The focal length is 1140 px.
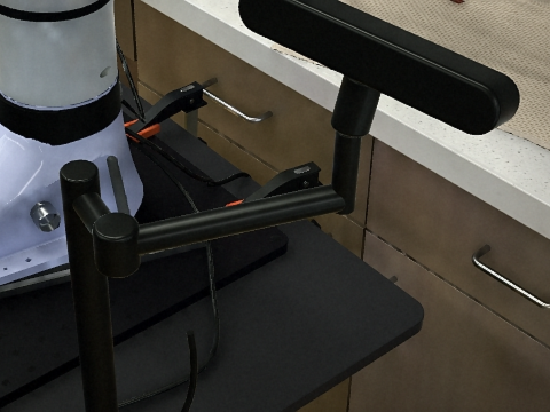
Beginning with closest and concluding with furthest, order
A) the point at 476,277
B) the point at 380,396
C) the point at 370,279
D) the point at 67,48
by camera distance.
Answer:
the point at 67,48 → the point at 370,279 → the point at 476,277 → the point at 380,396

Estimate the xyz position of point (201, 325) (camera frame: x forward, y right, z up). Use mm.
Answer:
(1045, -68, -110)

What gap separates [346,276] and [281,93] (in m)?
0.329

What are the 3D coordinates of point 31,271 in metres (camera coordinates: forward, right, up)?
(1.029, -0.221, -0.060)

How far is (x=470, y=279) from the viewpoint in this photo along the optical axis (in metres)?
1.247

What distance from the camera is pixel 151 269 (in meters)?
1.084

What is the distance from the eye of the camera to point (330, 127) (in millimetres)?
1316

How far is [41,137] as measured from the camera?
1003 mm

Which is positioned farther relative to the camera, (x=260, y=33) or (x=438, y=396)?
(x=438, y=396)

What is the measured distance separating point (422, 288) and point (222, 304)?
0.331 m

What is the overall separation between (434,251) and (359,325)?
0.247m

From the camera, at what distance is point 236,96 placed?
1429mm

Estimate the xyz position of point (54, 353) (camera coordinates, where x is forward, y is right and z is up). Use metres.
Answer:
(0.993, -0.193, -0.129)

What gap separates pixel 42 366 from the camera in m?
0.980

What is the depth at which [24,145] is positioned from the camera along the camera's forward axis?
3.304 ft

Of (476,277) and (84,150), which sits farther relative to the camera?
(476,277)

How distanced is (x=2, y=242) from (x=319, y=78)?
1.323 feet

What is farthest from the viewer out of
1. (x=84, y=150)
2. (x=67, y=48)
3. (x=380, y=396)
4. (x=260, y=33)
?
(x=380, y=396)

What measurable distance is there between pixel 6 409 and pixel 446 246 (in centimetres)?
52.5

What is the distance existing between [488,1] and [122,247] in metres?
0.823

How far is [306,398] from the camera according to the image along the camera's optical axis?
0.989m

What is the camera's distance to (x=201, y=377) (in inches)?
39.17

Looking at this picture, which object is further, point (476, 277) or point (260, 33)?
point (476, 277)
